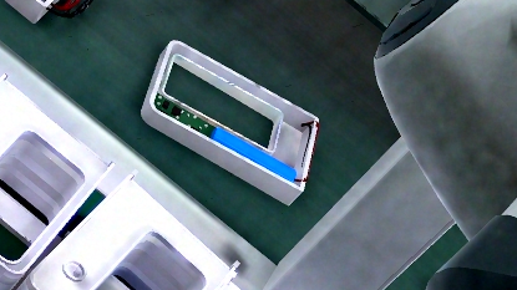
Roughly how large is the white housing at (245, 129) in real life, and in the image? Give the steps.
True size ≈ 10.0 cm
Endpoints: (152, 78), (310, 165)
Size in the image = √((310 − 152)² + (165 − 78)²) = 180 px
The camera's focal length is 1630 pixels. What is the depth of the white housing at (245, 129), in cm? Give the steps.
Depth = focal length × true size / size in the image = 1630 × 10.0 / 180 = 90.6 cm
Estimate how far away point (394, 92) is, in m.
0.492
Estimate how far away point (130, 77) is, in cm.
88.5
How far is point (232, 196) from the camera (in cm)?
87.3
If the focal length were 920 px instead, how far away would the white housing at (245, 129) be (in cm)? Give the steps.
Depth = focal length × true size / size in the image = 920 × 10.0 / 180 = 51.1 cm
